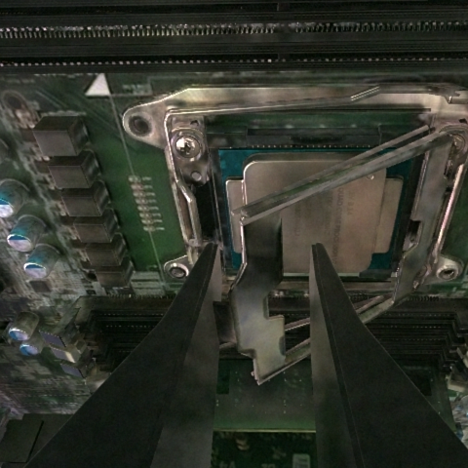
Query: fingertips to point (258, 51), forward component along the tool axis only in inches? Use a full sentence.
Result: Projected onto the approach axis, the distance from the fingertips to point (258, 51) comes to 0.5 in.
Query: Does the hand have to go higher or lower in its camera image to point at point (409, 58)? Use a full sentence.
Result: Per the wrist feed, pointing the jaws at point (409, 58) needs a move up.
Query: Operator question: how far should I jog the arm left/right and up/down to center on point (258, 51) in inches? Use a full sentence.
Result: Centering the claw on point (258, 51) means moving it 0.0 in left and 1.9 in up.
Query: How far apart sideways are the gripper tips and point (152, 40), and in what direction in inches? Use a full sentence.
Result: With respect to the gripper tips, the lateral displacement of point (152, 40) is 1.0 in left.
